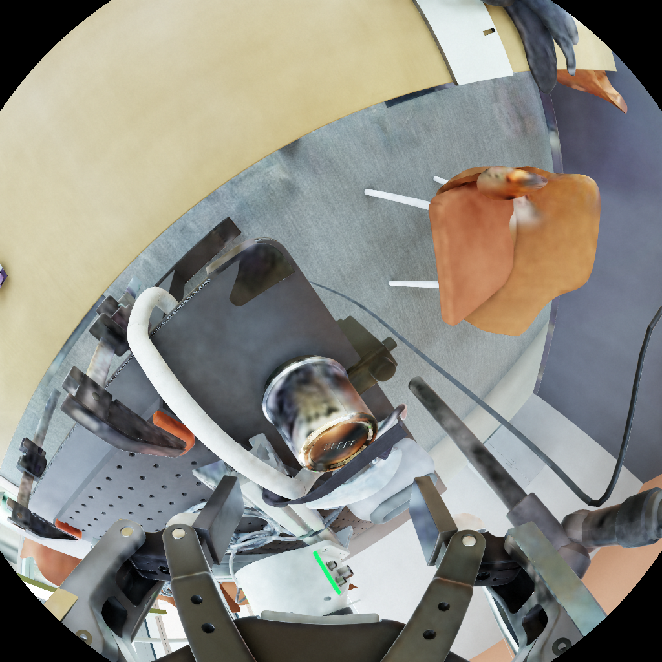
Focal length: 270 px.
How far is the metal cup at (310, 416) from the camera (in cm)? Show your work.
Physical span: about 6.1 cm
Opposite edges: (282, 437), (352, 385)
Span in the image = sqrt((352 - 282)^2 + (437 - 385)^2) = 87 px
Distance from the camera = focal length * physical span / span in the image = 270 * 6.1 / 87 = 18.9 cm
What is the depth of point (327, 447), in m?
0.165
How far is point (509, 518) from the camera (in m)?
0.110
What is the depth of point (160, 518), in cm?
21.7
